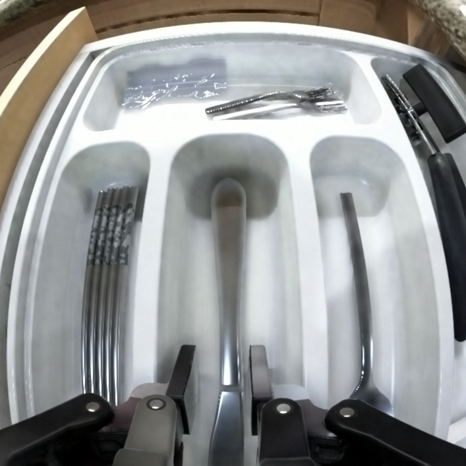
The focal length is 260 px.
Give me the in-plane correction for aiming the gripper at the black handled utensil at [458, 217].

Right 141 mm, up 65 mm

Give me the in-plane correction for aiming the gripper at the translucent bag at [171, 77].

Left 44 mm, up 173 mm

Give me the in-plane correction for aiming the gripper at the steel chopstick at [103, 281].

Left 64 mm, up 31 mm

